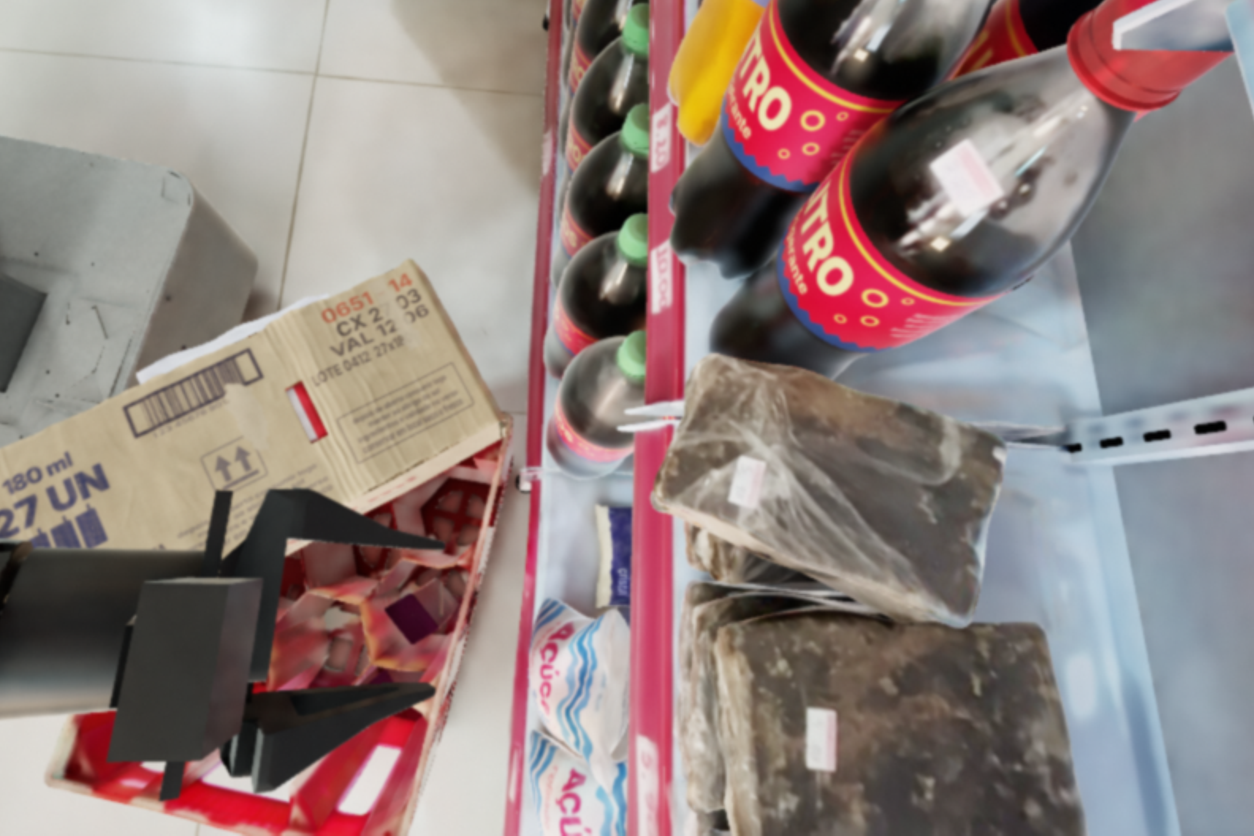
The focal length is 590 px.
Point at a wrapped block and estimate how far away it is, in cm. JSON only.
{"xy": [738, 440], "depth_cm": 25.7}
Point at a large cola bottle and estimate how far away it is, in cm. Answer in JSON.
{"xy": [988, 182], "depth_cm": 18.2}
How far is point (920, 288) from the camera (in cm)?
21.4
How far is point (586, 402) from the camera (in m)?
0.484
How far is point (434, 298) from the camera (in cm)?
51.6
